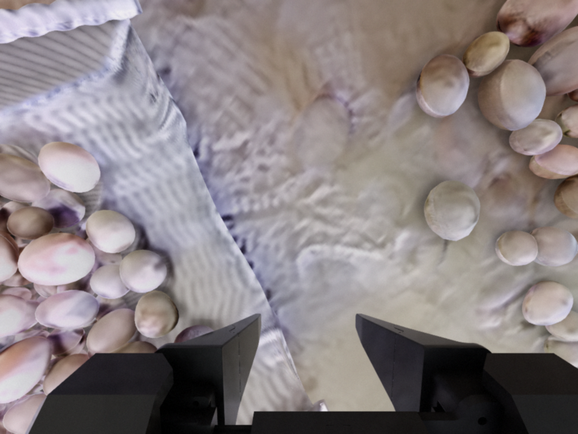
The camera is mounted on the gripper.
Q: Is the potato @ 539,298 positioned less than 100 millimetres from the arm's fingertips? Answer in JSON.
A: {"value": false}
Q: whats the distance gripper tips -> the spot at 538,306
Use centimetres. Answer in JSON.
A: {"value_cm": 25.8}
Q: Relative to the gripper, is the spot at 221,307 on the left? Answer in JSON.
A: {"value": true}
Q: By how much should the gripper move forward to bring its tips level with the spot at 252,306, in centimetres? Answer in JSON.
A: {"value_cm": 4.5}
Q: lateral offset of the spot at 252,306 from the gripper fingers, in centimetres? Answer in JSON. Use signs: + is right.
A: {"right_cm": -4.7}
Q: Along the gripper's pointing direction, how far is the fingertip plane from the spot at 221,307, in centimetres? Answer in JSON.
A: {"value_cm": 6.0}
